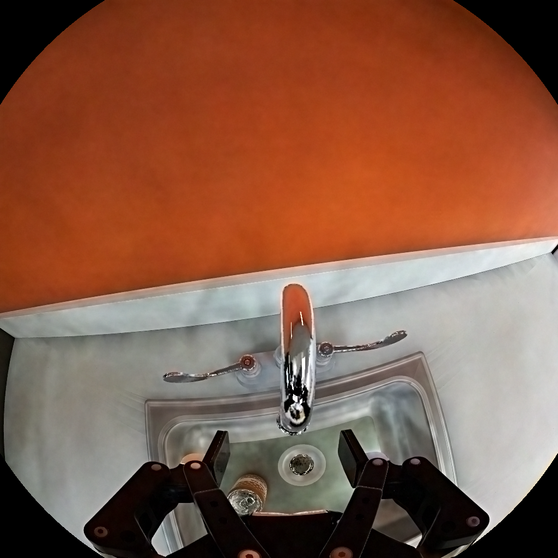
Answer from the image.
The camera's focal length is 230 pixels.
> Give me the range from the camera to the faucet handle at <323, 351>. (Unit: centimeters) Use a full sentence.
The faucet handle at <323, 351> has a depth from the camera of 27.6 cm.
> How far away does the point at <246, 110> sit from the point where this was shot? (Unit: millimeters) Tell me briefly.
The depth of the point at <246, 110> is 139 mm.
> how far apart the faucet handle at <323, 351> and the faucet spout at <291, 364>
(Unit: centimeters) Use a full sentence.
The faucet spout at <291, 364> lies at a distance from the faucet handle at <323, 351> of about 19.1 cm.
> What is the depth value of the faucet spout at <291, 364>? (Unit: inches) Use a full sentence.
The distance from the camera to the faucet spout at <291, 364> is 4.0 in.
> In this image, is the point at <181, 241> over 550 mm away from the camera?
No.
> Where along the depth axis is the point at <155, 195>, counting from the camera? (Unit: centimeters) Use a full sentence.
In camera coordinates, the point at <155, 195> has a depth of 18.2 cm.
